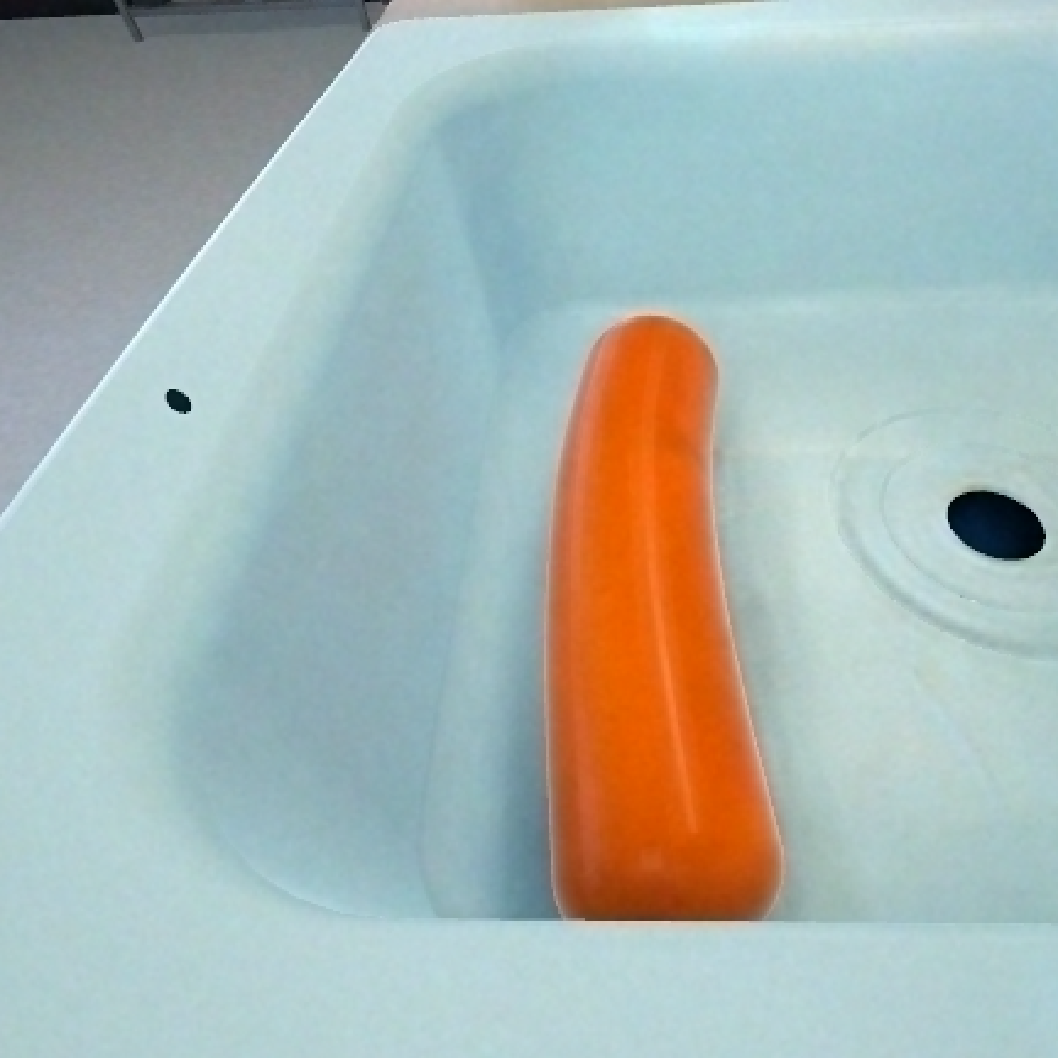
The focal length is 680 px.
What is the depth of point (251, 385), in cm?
7.3
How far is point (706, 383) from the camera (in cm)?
12.7
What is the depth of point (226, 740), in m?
0.057
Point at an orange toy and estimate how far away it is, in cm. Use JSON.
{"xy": [657, 821], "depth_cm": 7.2}
